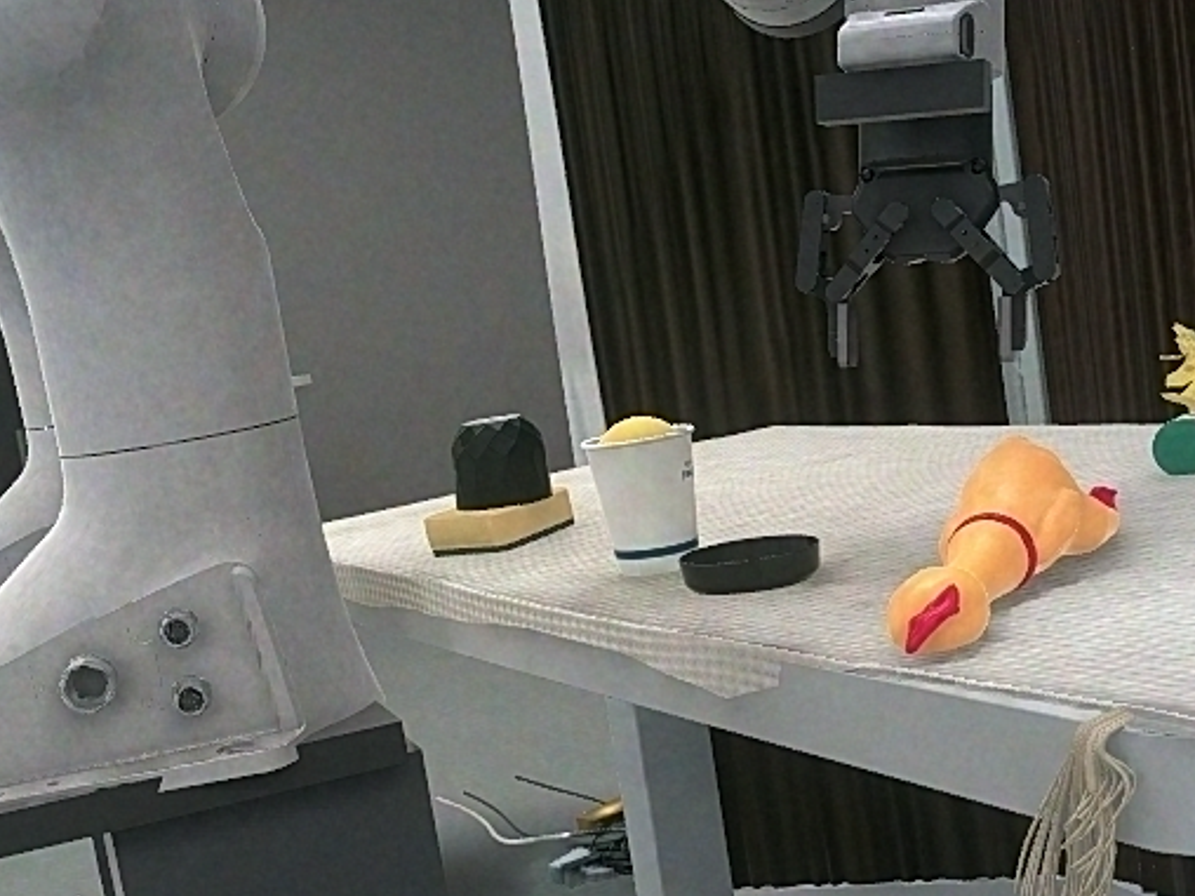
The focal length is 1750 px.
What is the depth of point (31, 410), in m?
1.243
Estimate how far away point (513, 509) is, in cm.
132.2
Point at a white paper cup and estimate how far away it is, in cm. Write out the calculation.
Location: (643, 492)
Opposite edges: (637, 439), (657, 573)
Size in pixels = sqrt((657 - 637)^2 + (573 - 439)^2) = 135 px
Physical size ≈ 8.6 cm
Distance = focal length * physical size / size in pixels = 1750 * 8.6 / 135 = 111.5 cm
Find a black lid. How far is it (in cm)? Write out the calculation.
Location: (718, 560)
Opposite edges: (682, 575), (820, 555)
Size in pixels = sqrt((820 - 682)^2 + (575 - 555)^2) = 139 px
Physical size ≈ 7.9 cm
Distance = focal length * physical size / size in pixels = 1750 * 7.9 / 139 = 99.5 cm
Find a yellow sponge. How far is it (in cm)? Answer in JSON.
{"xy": [495, 535], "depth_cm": 131.1}
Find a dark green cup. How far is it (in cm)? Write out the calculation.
Location: (504, 457)
Opposite edges: (452, 469), (545, 455)
Size in pixels = sqrt((545 - 452)^2 + (469 - 455)^2) = 94 px
Physical size ≈ 7.2 cm
Distance = focal length * physical size / size in pixels = 1750 * 7.2 / 94 = 134.0 cm
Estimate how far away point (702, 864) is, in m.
1.737
